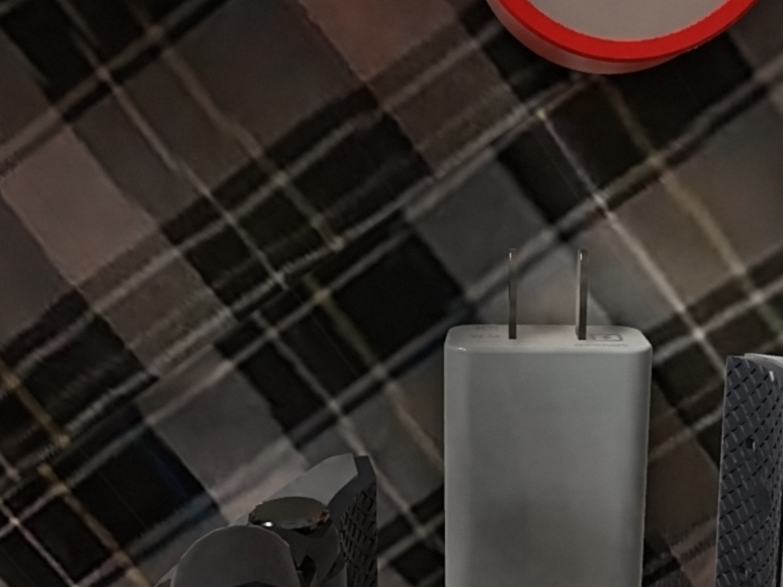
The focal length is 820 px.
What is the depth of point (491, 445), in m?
0.144
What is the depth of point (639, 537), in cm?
15.0
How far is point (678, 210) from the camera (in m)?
0.157
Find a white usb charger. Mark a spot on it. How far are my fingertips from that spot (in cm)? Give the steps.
Where the fingertips would meet: at (540, 492), depth: about 13.8 cm
White usb charger: at (559, 393), depth: about 14.2 cm
Forward = object depth - fingertip depth = 14.2 - 13.8 = 0.4 cm
Right of the fingertips: about 0.4 cm
Down from the fingertips: about -1.6 cm
Straight-line distance = sqrt(forward^2 + right^2 + down^2) = sqrt(0.4^2 + 0.4^2 + (-1.6)^2) = 1.7 cm
